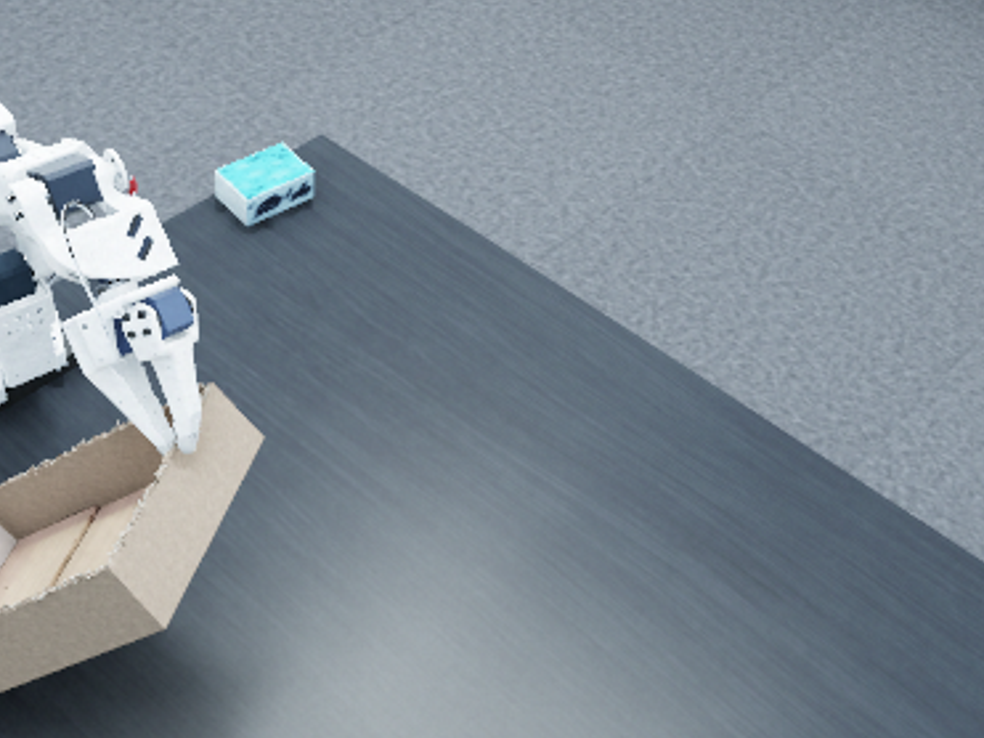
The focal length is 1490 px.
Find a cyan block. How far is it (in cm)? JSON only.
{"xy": [271, 168], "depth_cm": 130.1}
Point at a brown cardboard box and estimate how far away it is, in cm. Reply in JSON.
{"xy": [41, 577], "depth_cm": 95.6}
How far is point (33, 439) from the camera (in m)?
1.118
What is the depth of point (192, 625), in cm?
102.5
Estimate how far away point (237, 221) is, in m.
1.298
